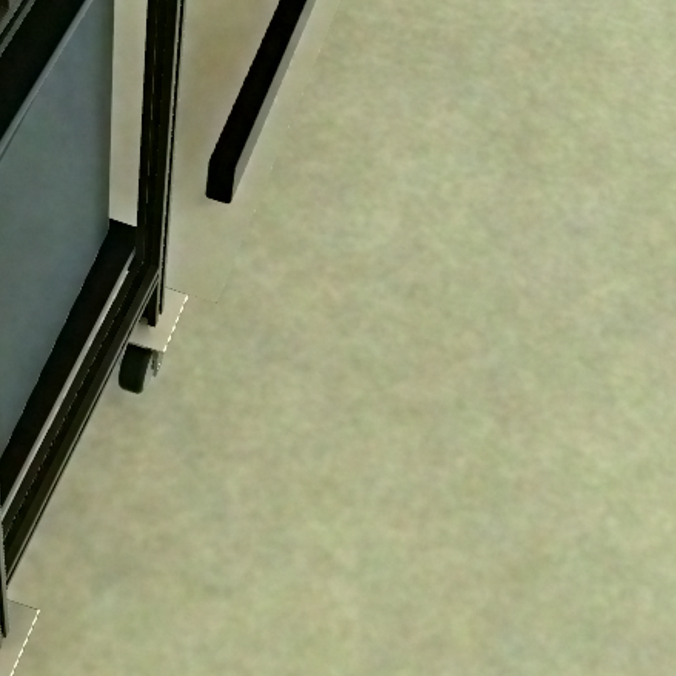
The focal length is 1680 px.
Operator: The surface at (108, 322) is how far from the camera?
Options: 0.6 m | 0.9 m | 1.2 m
Robot: 1.2 m
Operator: How far away does the surface at (77, 34) sit from the point where this was shot?
Options: 0.7 m | 1.0 m | 0.4 m | 0.3 m
Robot: 1.0 m
Operator: Camera-wise, the surface at (259, 71) or the surface at (43, 450), which is closer?
Options: the surface at (43, 450) | the surface at (259, 71)
Robot: the surface at (43, 450)
Operator: The surface at (96, 242) and the surface at (224, 142): which is further from the camera?
Options: the surface at (96, 242) | the surface at (224, 142)
Robot: the surface at (224, 142)
Operator: Distance of the surface at (136, 342) from the lens?
Options: 0.1 m | 0.3 m | 1.3 m | 0.6 m
Robot: 1.3 m
